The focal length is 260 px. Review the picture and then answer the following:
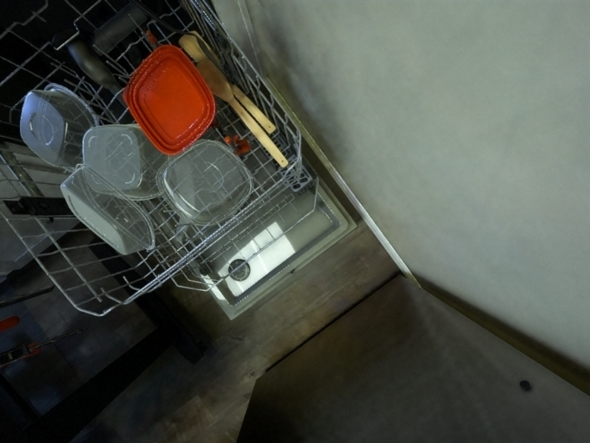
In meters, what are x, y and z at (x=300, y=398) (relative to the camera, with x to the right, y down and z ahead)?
(0.016, 0.518, 0.770)

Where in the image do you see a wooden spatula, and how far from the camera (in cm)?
[249, 104], 61.3 cm

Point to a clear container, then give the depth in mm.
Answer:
(91, 188), 516 mm

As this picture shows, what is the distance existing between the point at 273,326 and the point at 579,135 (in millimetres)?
1153

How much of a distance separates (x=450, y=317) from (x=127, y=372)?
0.90 meters

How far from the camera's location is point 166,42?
3.333ft

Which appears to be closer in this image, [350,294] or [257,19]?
[257,19]

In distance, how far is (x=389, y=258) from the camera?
113.5 centimetres

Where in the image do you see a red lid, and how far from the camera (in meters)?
(182, 91), 0.513 meters

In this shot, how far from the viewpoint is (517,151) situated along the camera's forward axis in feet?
0.84

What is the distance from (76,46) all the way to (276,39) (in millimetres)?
436

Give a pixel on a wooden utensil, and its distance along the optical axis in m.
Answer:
(215, 78), 0.603 m

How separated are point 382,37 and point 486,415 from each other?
0.56 meters

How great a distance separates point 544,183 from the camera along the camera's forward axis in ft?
0.83

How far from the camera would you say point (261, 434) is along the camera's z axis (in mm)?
743

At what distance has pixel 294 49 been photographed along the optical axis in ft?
1.97

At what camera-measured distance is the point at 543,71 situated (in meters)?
0.19

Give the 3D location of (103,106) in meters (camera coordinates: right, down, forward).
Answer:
(-0.751, -0.452, 1.033)

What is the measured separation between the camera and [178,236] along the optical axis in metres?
0.67

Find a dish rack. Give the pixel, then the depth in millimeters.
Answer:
(39, 207), 521 millimeters

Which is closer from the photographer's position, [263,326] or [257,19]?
[257,19]

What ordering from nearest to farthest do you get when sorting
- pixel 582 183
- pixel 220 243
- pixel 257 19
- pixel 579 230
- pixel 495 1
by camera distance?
pixel 495 1 < pixel 582 183 < pixel 579 230 < pixel 257 19 < pixel 220 243
